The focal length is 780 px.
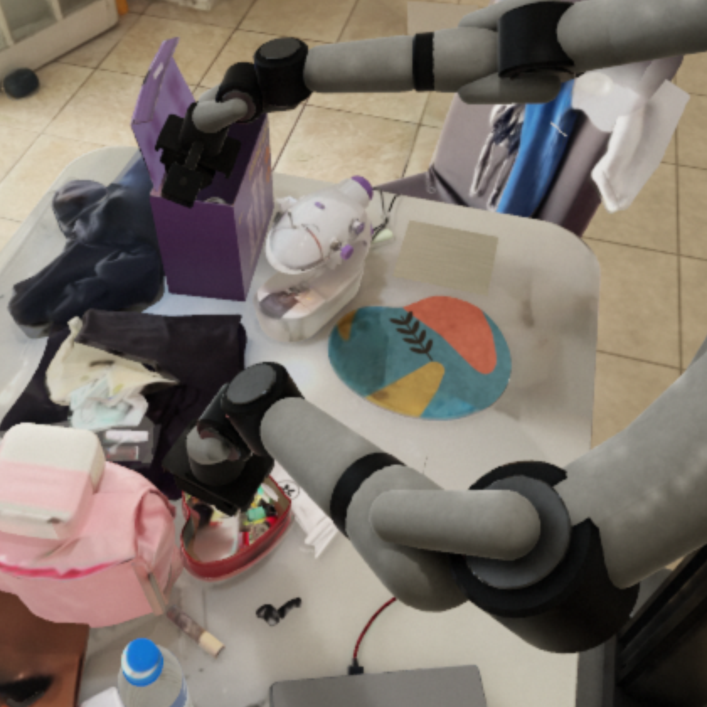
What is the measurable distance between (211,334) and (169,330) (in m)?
0.059

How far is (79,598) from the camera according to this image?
0.776 metres

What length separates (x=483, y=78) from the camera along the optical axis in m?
0.824

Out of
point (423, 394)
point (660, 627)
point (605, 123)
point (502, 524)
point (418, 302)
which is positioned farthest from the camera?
point (605, 123)

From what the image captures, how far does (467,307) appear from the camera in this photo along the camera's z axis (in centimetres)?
113.8

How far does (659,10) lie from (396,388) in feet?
1.779

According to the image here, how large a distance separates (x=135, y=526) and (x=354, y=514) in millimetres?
325

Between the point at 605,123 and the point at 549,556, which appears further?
the point at 605,123

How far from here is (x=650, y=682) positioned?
1265 mm

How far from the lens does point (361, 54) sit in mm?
833

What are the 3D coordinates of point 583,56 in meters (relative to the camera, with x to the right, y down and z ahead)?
(0.220, -0.288, 0.755)

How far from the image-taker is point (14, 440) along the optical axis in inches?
29.82

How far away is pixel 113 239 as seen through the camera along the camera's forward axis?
1.078m

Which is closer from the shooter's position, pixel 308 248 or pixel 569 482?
pixel 569 482

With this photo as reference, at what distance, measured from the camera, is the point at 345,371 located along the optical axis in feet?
3.484

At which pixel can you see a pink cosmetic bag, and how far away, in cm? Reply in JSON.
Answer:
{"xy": [68, 584], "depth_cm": 74.5}

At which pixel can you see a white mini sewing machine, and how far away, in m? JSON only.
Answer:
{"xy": [327, 275], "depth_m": 1.093}

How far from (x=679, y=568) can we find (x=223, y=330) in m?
0.702

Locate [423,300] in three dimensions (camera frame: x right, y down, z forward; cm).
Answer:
(9.7, -7.9, 114.2)
